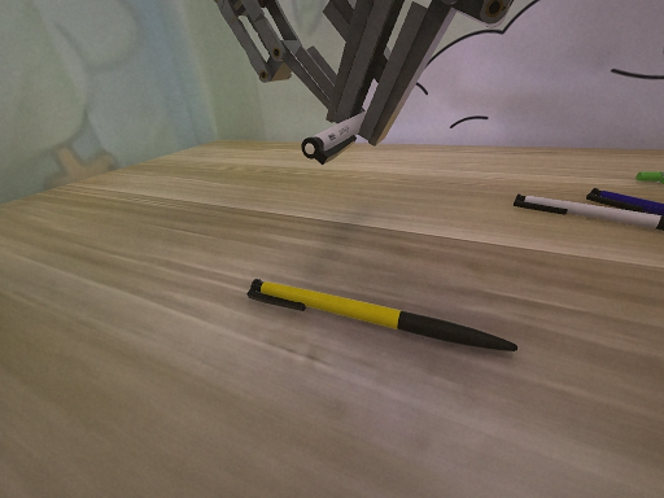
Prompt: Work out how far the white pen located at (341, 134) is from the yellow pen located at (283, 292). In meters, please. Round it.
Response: 0.09 m.

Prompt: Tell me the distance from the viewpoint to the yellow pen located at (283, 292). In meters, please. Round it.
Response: 0.17 m.

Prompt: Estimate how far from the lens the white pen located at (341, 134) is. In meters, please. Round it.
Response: 0.15 m.

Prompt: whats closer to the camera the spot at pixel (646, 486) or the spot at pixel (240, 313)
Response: The spot at pixel (646, 486).

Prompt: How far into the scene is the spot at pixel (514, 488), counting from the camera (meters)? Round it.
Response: 0.09 m.

